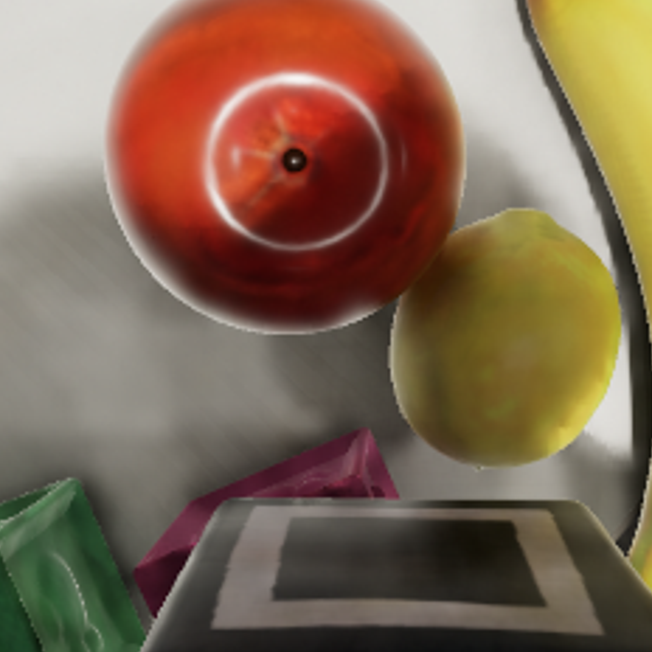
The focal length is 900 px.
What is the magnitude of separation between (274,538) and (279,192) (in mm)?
62

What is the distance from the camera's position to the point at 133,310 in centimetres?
24.4

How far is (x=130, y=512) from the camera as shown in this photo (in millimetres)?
249

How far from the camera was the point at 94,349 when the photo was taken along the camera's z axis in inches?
9.70

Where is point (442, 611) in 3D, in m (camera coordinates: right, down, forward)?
(0.017, 0.040, 0.124)

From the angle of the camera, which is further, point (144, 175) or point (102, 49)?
point (102, 49)

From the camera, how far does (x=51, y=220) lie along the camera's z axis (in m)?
0.24

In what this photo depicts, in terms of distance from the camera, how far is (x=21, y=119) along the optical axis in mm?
243

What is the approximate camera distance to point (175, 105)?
163mm

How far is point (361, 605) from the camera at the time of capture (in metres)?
0.13

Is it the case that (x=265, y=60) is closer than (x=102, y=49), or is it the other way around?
(x=265, y=60)

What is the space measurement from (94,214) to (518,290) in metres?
0.12

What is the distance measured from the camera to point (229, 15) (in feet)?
0.54

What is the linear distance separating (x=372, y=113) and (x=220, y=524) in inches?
3.16

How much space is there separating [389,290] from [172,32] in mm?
62

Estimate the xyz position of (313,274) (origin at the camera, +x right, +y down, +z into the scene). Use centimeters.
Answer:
(-0.2, -0.9, 16.9)
